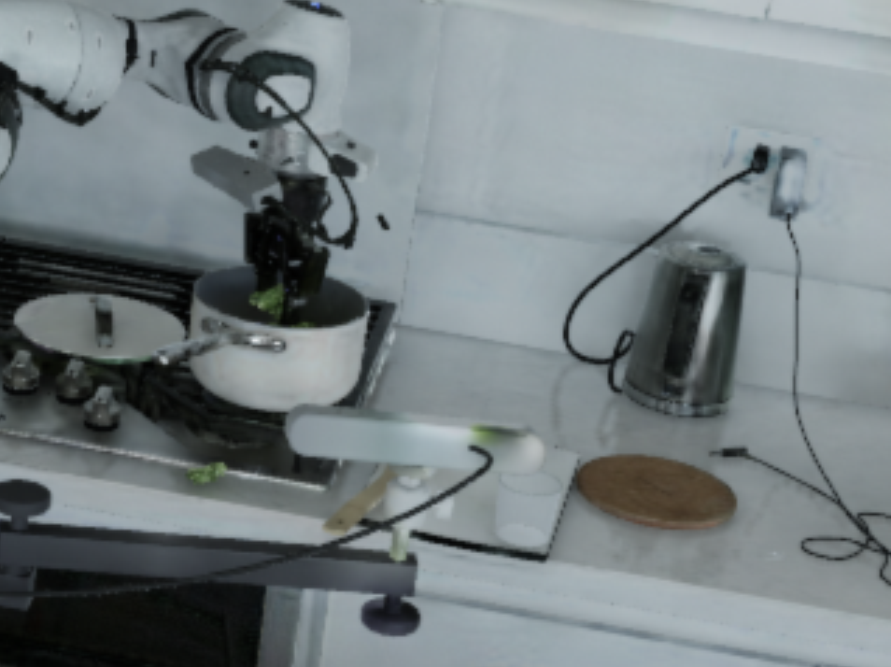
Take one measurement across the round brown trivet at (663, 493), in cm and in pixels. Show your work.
True size ≈ 18.1 cm
Endpoints: (577, 479), (736, 505)
Apparent size = √((736 - 577)² + (505 - 479)²) = 161 px
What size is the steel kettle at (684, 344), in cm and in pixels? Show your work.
True size ≈ 19.7 cm
Endpoints: (675, 403), (702, 244)
Apparent size = √((702 - 675)² + (403 - 244)²) = 161 px
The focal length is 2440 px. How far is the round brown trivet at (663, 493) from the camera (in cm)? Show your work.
Distance from the camera = focal length × true size / apparent size = 2440 × 18.1 / 161 = 274.3 cm
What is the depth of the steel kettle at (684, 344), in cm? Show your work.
Distance from the camera = focal length × true size / apparent size = 2440 × 19.7 / 161 = 298.6 cm
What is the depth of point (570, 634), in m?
2.641
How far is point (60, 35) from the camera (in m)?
2.342
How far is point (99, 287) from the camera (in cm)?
316.0
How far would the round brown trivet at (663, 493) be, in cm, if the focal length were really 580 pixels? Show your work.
Distance from the camera = focal length × true size / apparent size = 580 × 18.1 / 161 = 65.2 cm
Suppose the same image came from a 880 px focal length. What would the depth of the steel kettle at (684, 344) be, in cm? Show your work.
Distance from the camera = focal length × true size / apparent size = 880 × 19.7 / 161 = 107.7 cm
